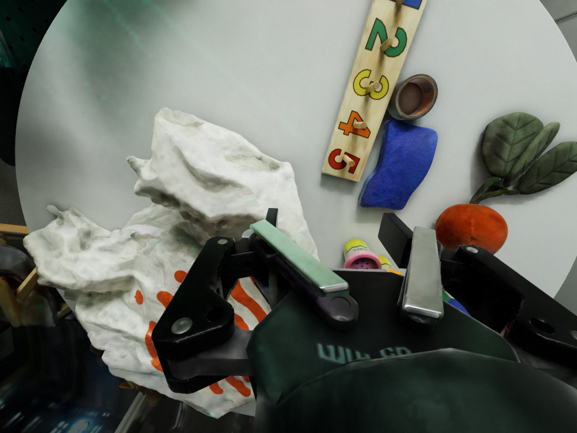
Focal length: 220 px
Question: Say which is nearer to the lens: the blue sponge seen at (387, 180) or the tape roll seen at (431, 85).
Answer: tape roll

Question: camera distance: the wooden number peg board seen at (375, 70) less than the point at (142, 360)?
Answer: yes

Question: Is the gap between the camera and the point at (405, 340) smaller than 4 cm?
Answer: no

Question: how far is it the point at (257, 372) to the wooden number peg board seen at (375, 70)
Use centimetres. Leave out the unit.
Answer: 30.5

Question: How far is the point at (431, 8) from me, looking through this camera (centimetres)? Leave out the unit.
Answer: 24.0

